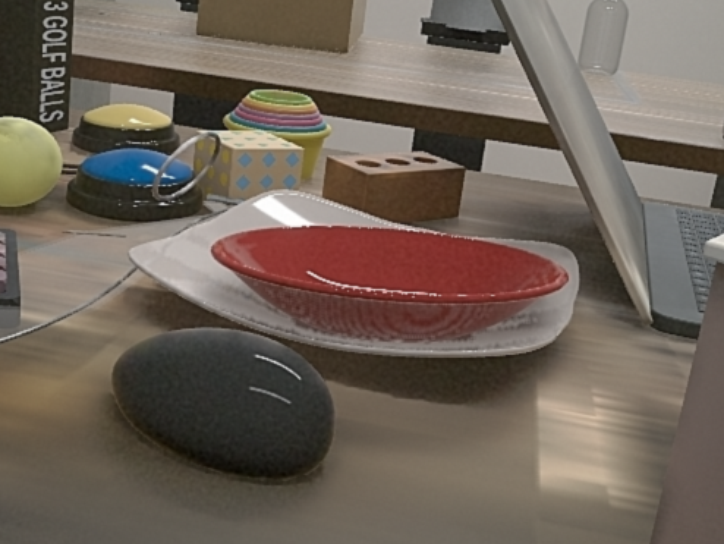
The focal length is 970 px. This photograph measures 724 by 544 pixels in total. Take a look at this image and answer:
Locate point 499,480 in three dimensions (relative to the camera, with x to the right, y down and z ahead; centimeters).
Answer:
(5.1, 7.7, 36.4)

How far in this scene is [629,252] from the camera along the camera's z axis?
0.579 meters

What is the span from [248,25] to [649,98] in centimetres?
53.0

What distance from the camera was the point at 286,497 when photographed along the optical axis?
333mm

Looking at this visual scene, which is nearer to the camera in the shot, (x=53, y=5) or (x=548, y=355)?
(x=548, y=355)

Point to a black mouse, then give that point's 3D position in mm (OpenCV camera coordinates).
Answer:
(280, 431), at (-28, 54, 331)

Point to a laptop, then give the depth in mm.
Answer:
(658, 239), 700 mm

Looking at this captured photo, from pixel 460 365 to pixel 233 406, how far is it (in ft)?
0.517

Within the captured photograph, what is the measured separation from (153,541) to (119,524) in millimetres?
14

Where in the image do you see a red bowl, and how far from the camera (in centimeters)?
(361,267), 53.0 centimeters

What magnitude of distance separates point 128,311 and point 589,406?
0.222 metres

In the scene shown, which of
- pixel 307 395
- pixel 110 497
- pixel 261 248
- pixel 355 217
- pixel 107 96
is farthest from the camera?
pixel 107 96

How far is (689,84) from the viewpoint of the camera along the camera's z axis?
1484 mm

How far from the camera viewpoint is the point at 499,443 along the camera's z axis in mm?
392

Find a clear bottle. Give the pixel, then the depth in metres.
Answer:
(607, 22), 1.405 metres

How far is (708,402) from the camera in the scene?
10.62 inches

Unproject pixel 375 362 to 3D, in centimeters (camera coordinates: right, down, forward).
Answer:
(0.6, 4.2, 45.1)

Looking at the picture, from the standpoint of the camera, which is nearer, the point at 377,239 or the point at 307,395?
the point at 307,395

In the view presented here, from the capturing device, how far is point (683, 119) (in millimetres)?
1052

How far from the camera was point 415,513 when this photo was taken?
334 millimetres

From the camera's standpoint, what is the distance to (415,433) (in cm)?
39.0
